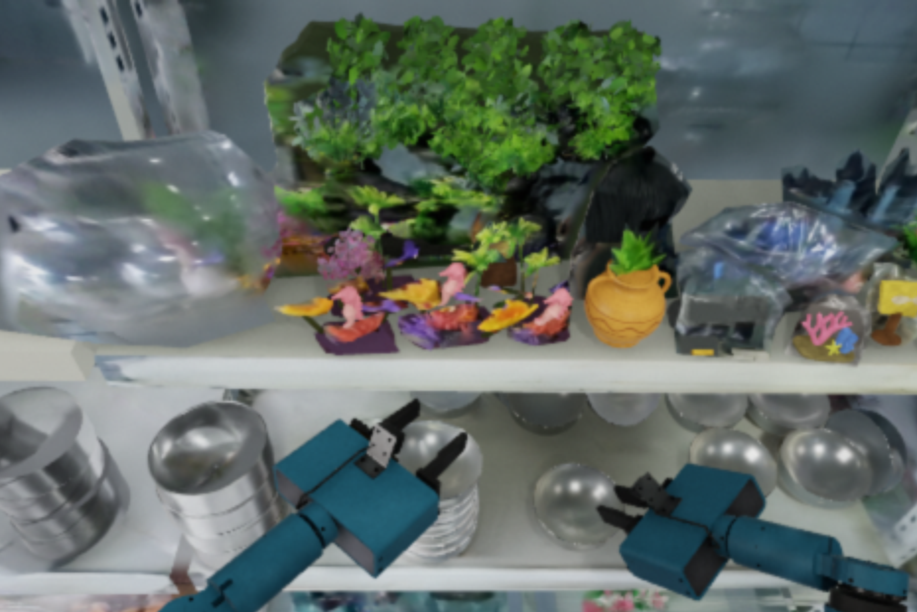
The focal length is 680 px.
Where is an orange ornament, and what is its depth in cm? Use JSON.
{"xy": [624, 316], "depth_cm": 59.3}
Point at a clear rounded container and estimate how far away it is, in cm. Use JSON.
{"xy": [95, 218], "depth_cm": 60.5}
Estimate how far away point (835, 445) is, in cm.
95.7
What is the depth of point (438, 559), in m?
0.824
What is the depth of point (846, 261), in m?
0.629
